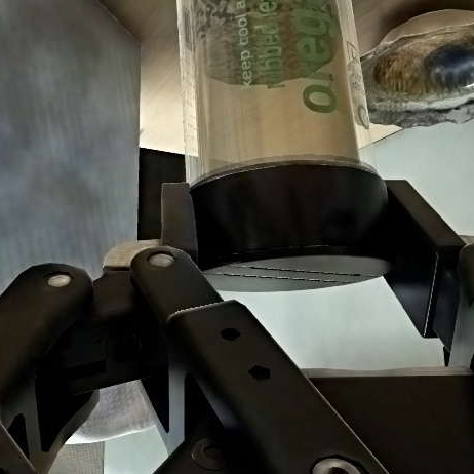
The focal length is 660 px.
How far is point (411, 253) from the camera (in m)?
0.141
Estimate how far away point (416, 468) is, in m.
0.078
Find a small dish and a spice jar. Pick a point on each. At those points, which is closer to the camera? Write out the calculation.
Small dish: at (473, 60), depth ~ 28.0 cm
Spice jar: at (238, 104), depth ~ 15.0 cm
Comparison: 15.0 < 28.0
Answer: spice jar
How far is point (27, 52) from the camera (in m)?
0.205
